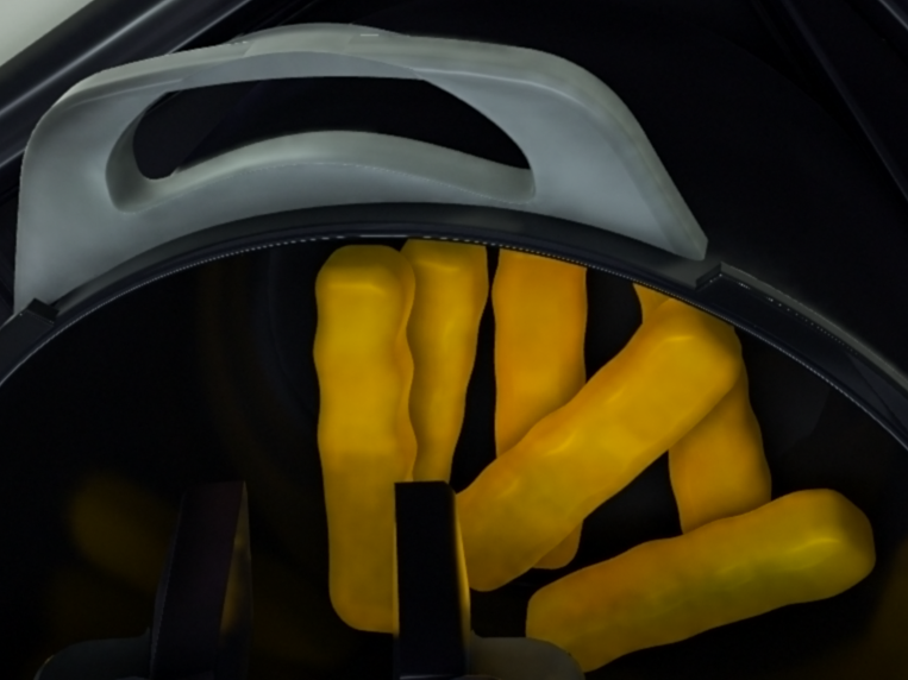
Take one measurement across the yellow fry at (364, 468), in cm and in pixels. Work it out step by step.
Actual size ≈ 5.4 cm
Opposite edges: (363, 245), (366, 629)
Apparent size = √((366 − 363)² + (629 − 245)²) = 384 px
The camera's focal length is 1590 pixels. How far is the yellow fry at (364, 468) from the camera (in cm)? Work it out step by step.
Distance = focal length × actual size ÷ apparent size = 1590 × 5.4 ÷ 384 = 22.4 cm
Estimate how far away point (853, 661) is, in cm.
20.5
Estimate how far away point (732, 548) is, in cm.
21.2
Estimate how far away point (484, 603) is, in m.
0.249
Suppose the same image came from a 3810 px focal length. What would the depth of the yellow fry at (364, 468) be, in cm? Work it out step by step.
Distance = focal length × actual size ÷ apparent size = 3810 × 5.4 ÷ 384 = 53.6 cm
